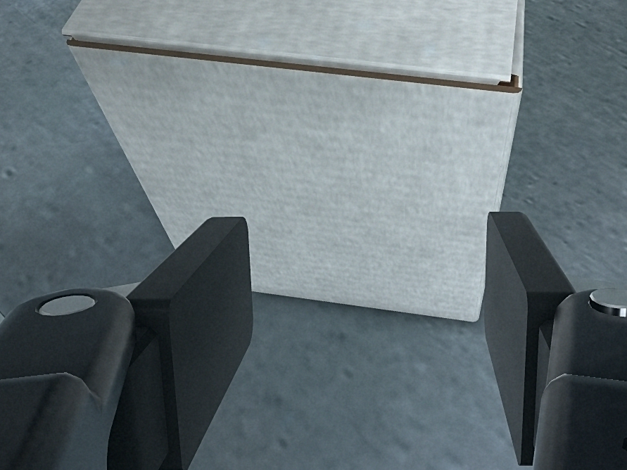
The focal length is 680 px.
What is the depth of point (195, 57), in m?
0.197
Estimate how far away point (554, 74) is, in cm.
40.0
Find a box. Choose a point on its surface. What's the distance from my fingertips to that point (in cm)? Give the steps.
Where the fingertips would meet: at (369, 271), depth ~ 11.4 cm
Box: at (402, 26), depth ~ 20.1 cm
Ahead = object depth - fingertip depth = 20.1 - 11.4 = 8.7 cm
Right of the fingertips ~ 0.5 cm
Down from the fingertips ~ -6.3 cm
Total distance = sqrt(ahead**2 + right**2 + down**2) = sqrt(8.7**2 + 0.5**2 + (-6.3)**2) = 10.8 cm
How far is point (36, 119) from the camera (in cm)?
38.0
